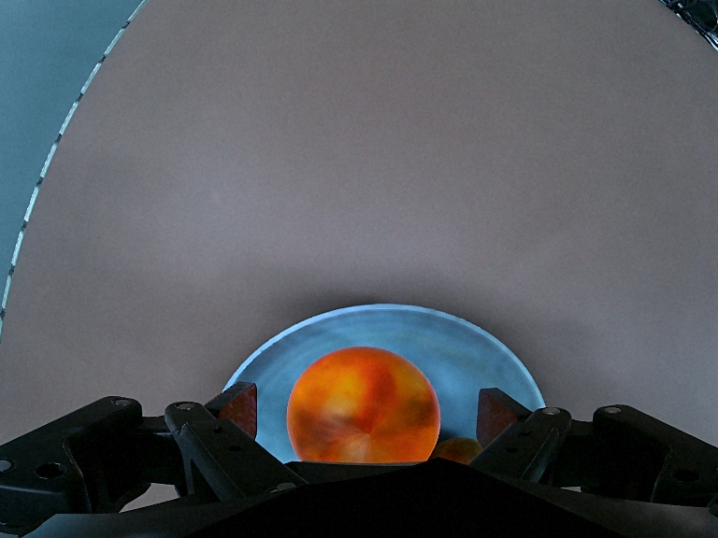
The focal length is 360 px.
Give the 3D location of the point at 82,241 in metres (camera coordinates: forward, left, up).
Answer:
(0.208, 0.201, 0.020)

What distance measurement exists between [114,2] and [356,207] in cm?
182.4

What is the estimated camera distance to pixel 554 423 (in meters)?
0.07

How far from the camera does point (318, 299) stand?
0.21 metres

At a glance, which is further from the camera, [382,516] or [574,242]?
[574,242]

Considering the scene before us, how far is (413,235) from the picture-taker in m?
0.21

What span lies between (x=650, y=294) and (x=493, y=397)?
0.20 metres

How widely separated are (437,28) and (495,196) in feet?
0.45

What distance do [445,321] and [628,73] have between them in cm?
28.8

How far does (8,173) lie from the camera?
3.197 feet

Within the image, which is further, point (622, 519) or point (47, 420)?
point (47, 420)

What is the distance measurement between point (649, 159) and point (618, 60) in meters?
0.10

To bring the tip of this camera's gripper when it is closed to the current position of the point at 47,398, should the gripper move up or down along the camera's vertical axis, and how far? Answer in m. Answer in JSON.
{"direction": "down", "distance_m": 0.045}

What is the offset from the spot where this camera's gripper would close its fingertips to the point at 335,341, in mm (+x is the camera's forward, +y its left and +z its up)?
(55, 18, 17)

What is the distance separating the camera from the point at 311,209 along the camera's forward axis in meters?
0.21

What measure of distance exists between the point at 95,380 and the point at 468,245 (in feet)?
0.89

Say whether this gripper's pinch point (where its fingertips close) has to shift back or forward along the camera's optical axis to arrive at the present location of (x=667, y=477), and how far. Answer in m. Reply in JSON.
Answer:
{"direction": "back", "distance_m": 0.102}

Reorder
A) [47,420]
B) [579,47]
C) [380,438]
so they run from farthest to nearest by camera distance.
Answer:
[579,47] > [47,420] > [380,438]

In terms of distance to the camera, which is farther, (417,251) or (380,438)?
(417,251)

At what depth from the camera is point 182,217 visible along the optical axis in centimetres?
21.0

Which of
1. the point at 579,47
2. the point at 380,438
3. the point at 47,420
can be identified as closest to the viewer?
the point at 380,438

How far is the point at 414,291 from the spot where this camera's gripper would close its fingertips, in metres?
0.09

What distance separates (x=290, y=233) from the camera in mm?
210

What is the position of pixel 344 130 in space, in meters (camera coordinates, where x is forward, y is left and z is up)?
(0.216, 0.009, 0.088)

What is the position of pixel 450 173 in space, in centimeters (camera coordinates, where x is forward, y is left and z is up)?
(21.4, -5.7, 6.0)

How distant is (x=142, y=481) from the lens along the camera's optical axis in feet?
0.24

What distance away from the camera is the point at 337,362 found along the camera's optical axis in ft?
0.48
